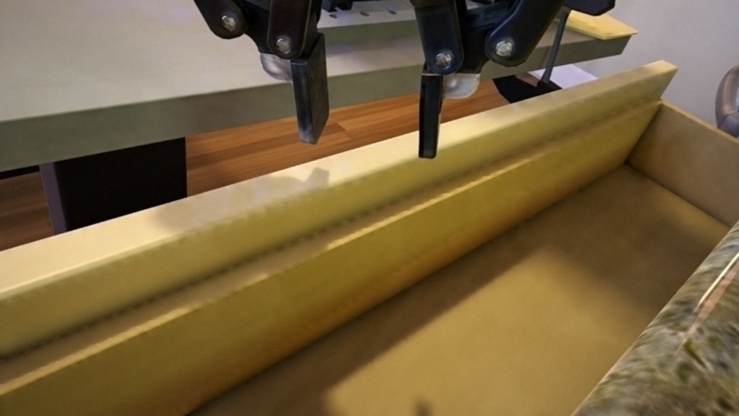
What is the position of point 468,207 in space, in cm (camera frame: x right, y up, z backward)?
(5.8, 0.0, -32.4)

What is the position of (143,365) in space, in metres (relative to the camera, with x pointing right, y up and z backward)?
(-0.079, -0.055, -0.194)

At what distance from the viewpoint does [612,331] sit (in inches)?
13.83

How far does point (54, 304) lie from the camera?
0.540 feet

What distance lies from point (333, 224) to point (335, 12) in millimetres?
143

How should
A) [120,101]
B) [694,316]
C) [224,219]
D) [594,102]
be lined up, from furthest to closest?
[594,102] > [120,101] > [224,219] > [694,316]

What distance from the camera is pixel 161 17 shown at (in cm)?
29.3

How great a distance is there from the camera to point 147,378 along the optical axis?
0.20 m

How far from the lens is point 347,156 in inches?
9.94

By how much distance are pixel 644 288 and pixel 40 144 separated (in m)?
0.38

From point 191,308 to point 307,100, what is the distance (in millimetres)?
85

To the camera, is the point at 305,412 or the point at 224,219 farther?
the point at 305,412

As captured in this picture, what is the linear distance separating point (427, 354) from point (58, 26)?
0.797 feet

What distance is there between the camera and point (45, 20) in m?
0.26

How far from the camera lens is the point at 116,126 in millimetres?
224

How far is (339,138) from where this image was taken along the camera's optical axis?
2.00 metres

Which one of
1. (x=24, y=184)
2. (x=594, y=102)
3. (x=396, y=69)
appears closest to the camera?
(x=396, y=69)

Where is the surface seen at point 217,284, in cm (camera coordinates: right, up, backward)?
(-5.7, -2.8, -20.6)

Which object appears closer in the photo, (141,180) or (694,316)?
(694,316)

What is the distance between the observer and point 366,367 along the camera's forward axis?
280 millimetres

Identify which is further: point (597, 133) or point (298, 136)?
point (298, 136)

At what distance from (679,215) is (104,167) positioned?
48.1 cm

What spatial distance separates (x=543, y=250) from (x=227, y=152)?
1.47 metres
